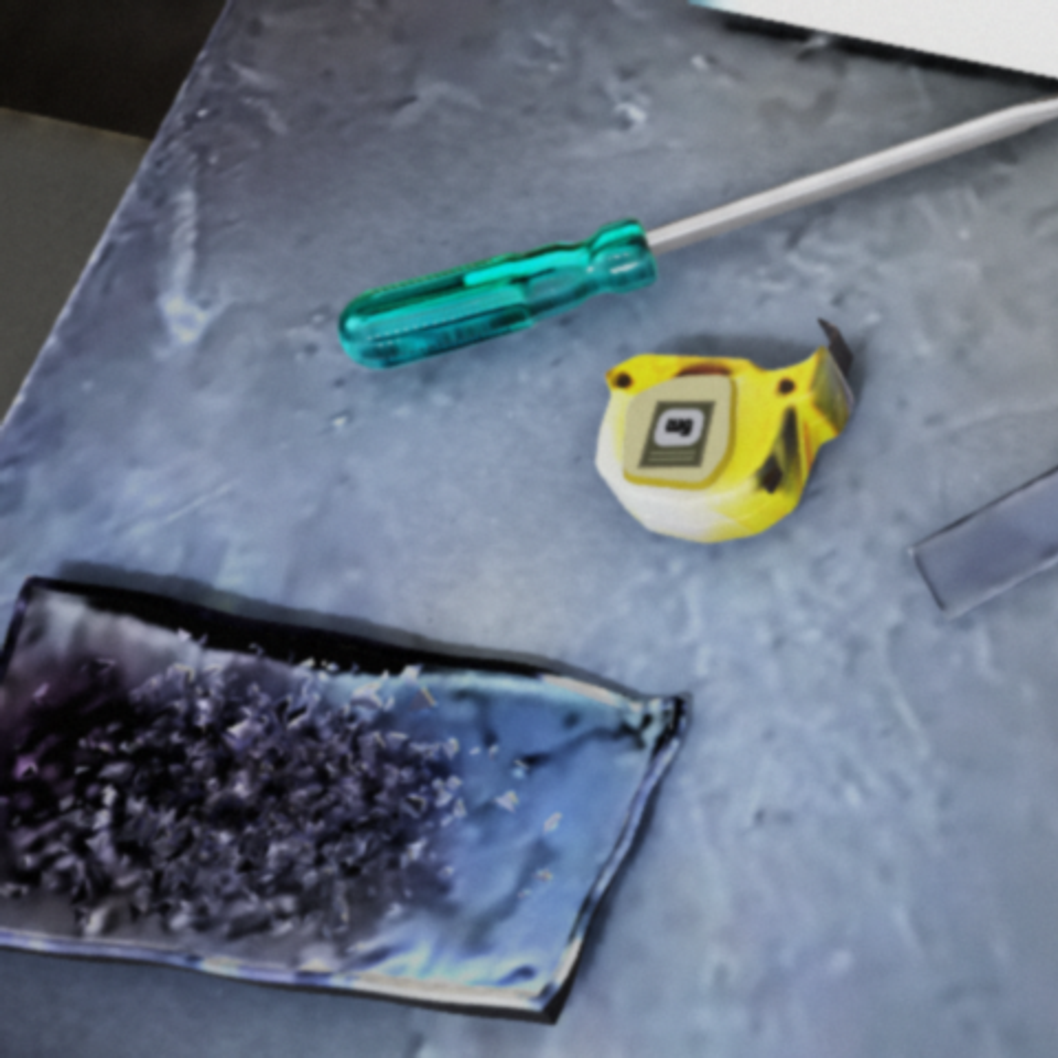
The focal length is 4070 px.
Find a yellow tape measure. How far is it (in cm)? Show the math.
Location: (668, 441)
Endpoints: (597, 465), (850, 413)
Size in pixels = √((850 − 597)² + (465 − 413)²) = 258 px
Physical size ≈ 7.1 cm
Depth = focal length × physical size / size in pixels = 4070 × 7.1 / 258 = 112.0 cm
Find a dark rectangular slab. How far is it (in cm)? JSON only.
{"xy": [179, 840], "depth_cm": 110.8}
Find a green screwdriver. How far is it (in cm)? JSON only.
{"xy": [527, 292], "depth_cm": 116.1}
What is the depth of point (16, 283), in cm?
204.3
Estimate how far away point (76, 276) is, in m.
2.034
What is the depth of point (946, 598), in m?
1.087
